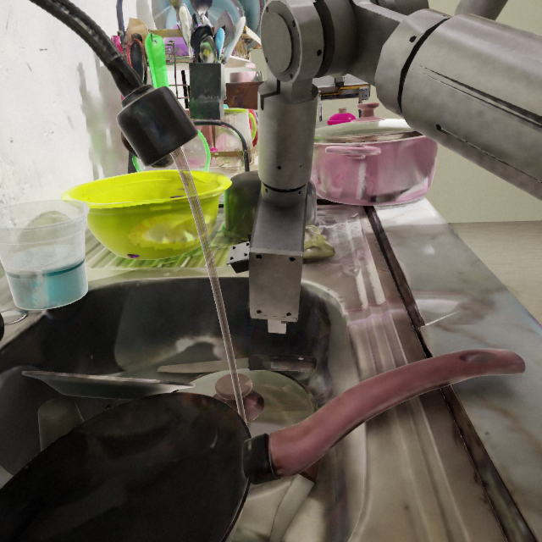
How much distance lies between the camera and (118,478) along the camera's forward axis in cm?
43.8

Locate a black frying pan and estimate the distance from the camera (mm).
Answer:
(146,492), 411 mm

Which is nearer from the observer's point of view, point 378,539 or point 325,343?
point 378,539

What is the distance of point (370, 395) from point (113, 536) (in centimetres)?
24.0

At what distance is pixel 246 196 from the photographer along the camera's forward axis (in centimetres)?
71.7

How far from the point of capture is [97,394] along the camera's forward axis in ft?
1.526

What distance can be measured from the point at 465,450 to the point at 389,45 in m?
0.249

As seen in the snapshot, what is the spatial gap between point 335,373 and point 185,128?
0.329 metres

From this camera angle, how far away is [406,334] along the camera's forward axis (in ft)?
1.404

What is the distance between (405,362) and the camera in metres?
0.384

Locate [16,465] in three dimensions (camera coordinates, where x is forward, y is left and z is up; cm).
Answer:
(47.8, 26.0, -19.9)

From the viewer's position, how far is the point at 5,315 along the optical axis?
535 mm

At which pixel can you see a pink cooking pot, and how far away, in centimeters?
(406, 173), 77.8 centimeters

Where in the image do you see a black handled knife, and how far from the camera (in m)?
[283, 364], 0.583 m

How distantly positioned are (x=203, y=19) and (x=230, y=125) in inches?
7.61

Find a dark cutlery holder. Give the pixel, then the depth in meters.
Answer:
[207, 85], 0.867 meters

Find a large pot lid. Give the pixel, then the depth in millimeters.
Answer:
(392,128), 767 millimeters

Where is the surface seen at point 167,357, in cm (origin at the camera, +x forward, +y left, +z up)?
(65.0, 14.4, -12.1)

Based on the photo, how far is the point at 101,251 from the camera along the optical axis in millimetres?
724

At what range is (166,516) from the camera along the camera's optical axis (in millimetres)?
380

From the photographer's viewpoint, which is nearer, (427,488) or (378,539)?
(378,539)

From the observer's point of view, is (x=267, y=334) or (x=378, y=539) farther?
(x=267, y=334)

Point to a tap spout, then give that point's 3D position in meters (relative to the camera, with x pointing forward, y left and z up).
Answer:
[150,137], at (0.349, 0.090, 0.100)
